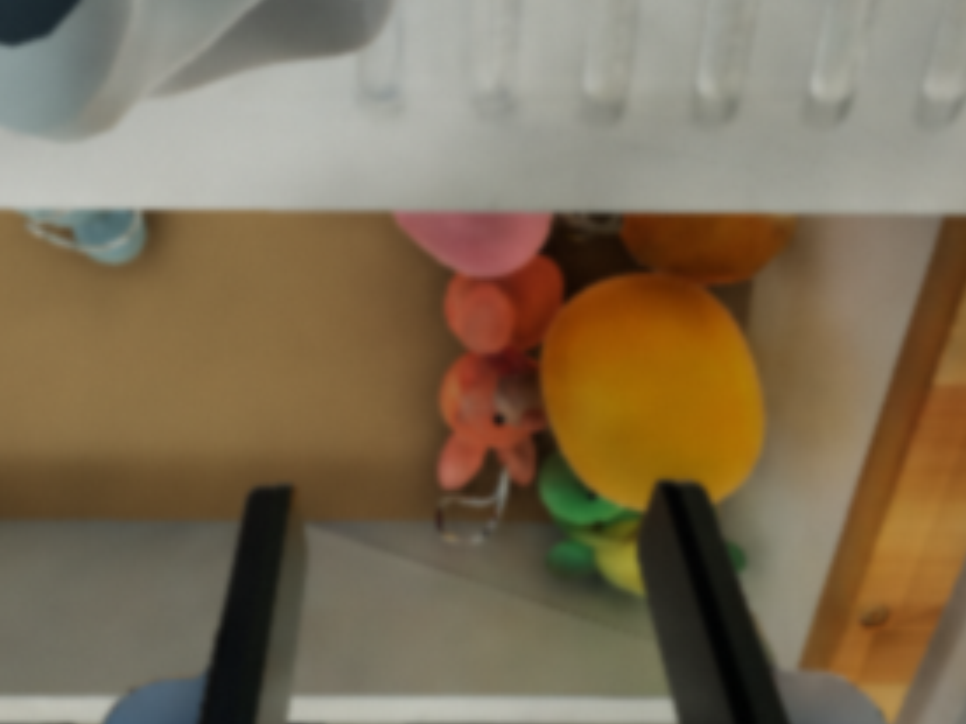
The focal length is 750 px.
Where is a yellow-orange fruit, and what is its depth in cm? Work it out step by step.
Pixel: (624, 403)
Opposite edges: (546, 400), (758, 379)
Apparent span = √((758 - 546)² + (400 - 379)²) = 213 px
Actual span ≈ 5.4 cm
Distance from the camera = focal length × actual span / apparent span = 750 × 5.4 / 213 = 19.0 cm
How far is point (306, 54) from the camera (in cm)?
6.9
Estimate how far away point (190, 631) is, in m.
0.23
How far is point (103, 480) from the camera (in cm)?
26.4
